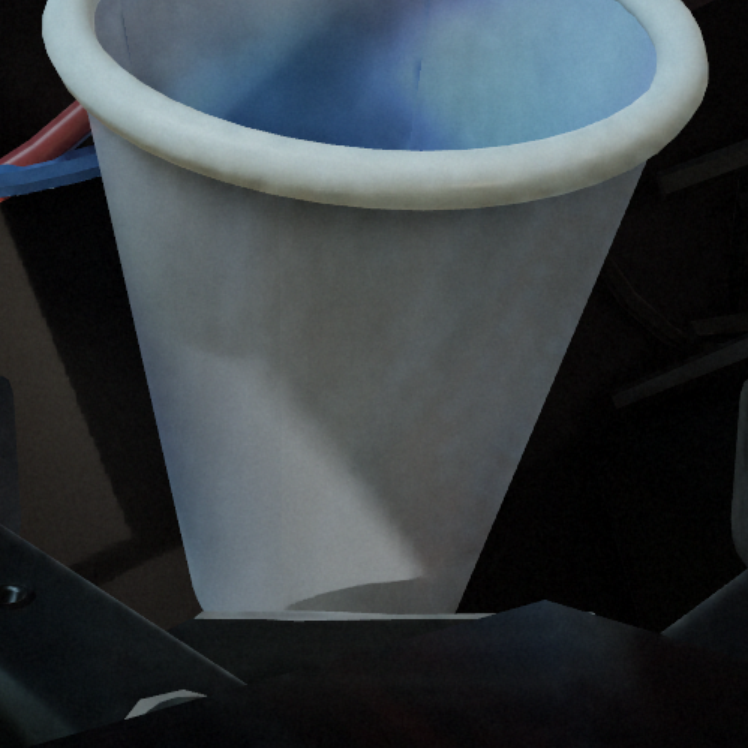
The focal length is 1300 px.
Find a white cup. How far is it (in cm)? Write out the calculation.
Location: (393, 362)
Edges: (132, 310), (643, 170)
Size in the image = √((643 − 132)² + (310 − 170)²) = 530 px
Physical size ≈ 7.0 cm
Distance from the camera = focal length × physical size / size in the image = 1300 × 7.0 / 530 = 17.2 cm
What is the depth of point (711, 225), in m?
0.28
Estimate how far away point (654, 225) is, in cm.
27.2
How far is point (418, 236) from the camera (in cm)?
14.8
